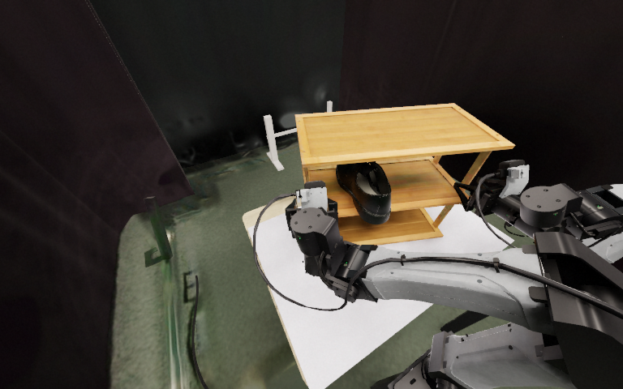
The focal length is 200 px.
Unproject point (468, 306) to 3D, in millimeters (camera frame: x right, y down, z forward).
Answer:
(171, 122, 222)

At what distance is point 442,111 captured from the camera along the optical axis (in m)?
0.57

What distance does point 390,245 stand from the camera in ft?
2.30

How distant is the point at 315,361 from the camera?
0.48 meters

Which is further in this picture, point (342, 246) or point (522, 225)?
point (522, 225)

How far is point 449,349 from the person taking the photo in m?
0.35

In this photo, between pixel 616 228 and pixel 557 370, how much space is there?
35.1 cm

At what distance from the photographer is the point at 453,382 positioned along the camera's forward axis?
0.34 meters

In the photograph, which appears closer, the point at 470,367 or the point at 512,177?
the point at 470,367

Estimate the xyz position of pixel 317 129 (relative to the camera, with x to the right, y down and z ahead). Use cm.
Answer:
(1.5, -16.4, 51.2)

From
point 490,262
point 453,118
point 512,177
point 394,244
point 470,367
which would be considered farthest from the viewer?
point 394,244

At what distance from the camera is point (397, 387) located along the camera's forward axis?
42.8cm

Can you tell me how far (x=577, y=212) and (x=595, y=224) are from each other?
0.04 metres

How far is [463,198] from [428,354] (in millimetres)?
385

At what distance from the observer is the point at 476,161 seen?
53.3 cm

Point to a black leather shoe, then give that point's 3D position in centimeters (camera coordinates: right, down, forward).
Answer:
(374, 185), at (17.9, -2.4, 58.3)

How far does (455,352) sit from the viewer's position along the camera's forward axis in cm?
33.0

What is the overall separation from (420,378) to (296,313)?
0.31m
